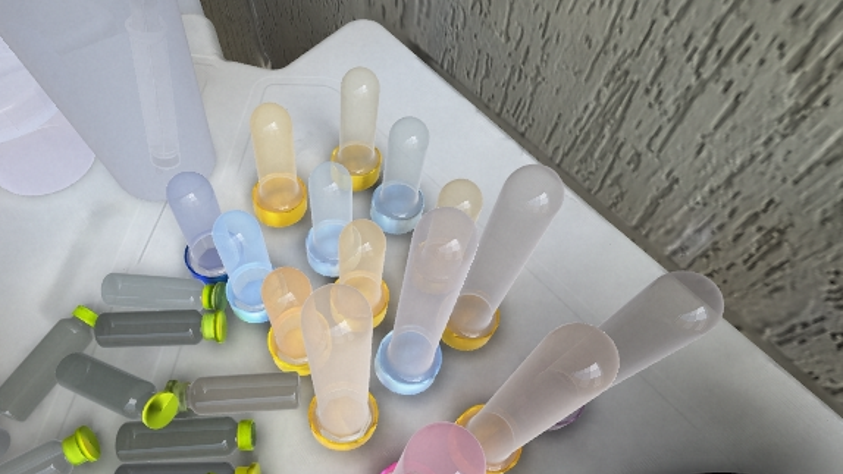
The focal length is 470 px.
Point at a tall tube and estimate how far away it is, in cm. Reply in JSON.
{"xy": [331, 355], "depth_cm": 13.5}
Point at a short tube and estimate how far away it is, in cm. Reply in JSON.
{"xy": [275, 122], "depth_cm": 23.1}
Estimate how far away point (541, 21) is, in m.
0.310
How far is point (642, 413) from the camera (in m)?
0.248
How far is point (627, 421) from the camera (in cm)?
24.6
